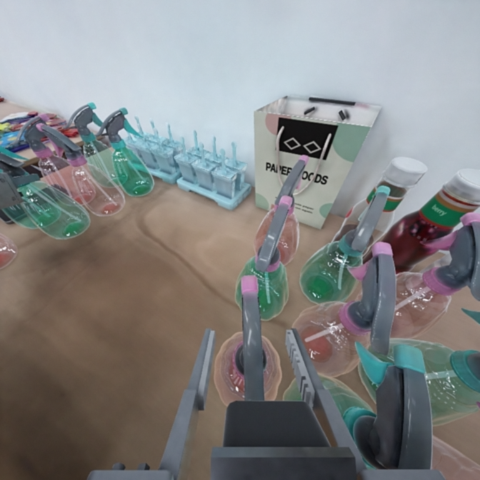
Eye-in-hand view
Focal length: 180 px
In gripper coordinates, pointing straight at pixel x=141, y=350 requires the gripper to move down.
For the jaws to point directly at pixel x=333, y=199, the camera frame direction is up.
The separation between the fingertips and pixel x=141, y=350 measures 24.5 cm.
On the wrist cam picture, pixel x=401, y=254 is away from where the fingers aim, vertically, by 0.4 cm up.
